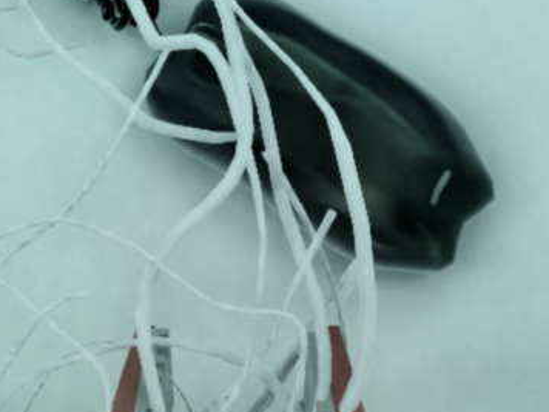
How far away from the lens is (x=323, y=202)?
197mm

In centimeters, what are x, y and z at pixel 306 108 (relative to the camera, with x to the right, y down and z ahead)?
(0.9, -2.8, 19.4)

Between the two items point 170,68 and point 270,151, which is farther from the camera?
point 170,68

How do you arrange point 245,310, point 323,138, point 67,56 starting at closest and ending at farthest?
point 245,310 < point 67,56 < point 323,138

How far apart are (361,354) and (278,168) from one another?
38mm

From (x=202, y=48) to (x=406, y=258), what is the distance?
10.6cm

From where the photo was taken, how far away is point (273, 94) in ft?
0.644

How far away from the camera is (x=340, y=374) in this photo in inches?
5.03

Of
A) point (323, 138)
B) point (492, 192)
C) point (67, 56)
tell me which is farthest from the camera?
point (492, 192)

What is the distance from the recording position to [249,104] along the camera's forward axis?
0.412 feet

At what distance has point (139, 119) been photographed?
5.46 inches

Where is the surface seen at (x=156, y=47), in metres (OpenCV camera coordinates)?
(-0.023, -0.031, 0.129)

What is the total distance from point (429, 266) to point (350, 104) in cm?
5.6

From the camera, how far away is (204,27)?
20.7cm

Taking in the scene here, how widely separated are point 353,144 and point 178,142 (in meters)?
0.059

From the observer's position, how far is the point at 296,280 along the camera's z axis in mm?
126

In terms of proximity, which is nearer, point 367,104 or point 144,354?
point 144,354

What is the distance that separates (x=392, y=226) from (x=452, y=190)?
0.072 feet

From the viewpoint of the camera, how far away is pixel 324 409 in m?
0.121

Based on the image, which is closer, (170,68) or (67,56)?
(67,56)

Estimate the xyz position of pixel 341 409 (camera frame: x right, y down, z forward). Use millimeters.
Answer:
(12, 36, 120)

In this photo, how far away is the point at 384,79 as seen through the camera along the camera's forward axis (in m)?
0.198
